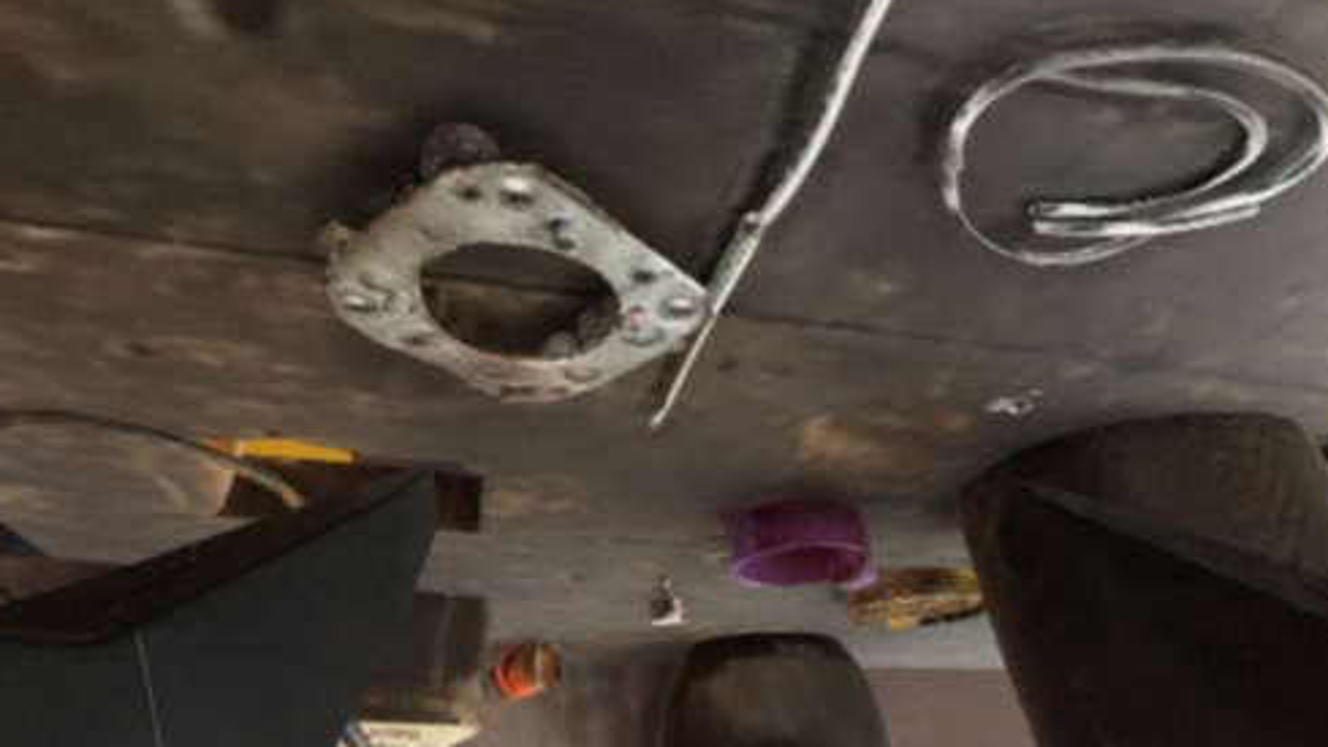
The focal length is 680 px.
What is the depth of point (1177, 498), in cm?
19.1
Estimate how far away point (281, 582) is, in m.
0.068
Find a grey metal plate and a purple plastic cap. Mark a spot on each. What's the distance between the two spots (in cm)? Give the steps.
Grey metal plate: at (400, 245), depth ≈ 11.7 cm
Purple plastic cap: at (837, 528), depth ≈ 24.3 cm
Gap across the image ≈ 13.4 cm
Depth gap = 24.3 − 11.7 = 12.6 cm
Total distance = √(gap across the image² + depth gap²) = √(13.4² + 12.6²) = 18.4 cm
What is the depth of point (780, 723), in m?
0.394
